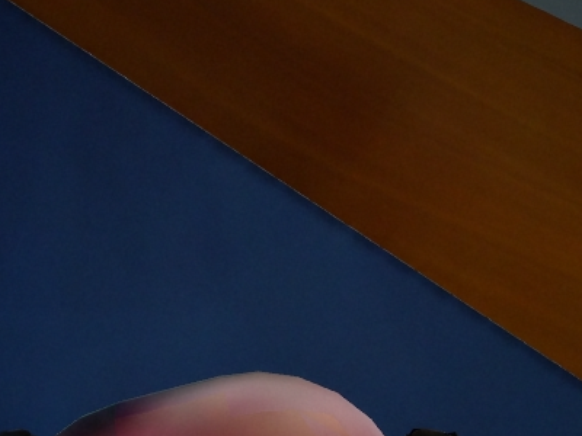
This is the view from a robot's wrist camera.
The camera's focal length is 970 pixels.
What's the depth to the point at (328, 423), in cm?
8.0 centimeters
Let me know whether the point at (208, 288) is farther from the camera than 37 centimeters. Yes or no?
No
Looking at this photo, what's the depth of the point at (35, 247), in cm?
19.1 centimeters
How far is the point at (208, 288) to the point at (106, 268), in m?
0.020 meters
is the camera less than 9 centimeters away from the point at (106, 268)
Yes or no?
No
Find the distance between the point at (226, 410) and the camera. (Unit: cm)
8.0 centimeters
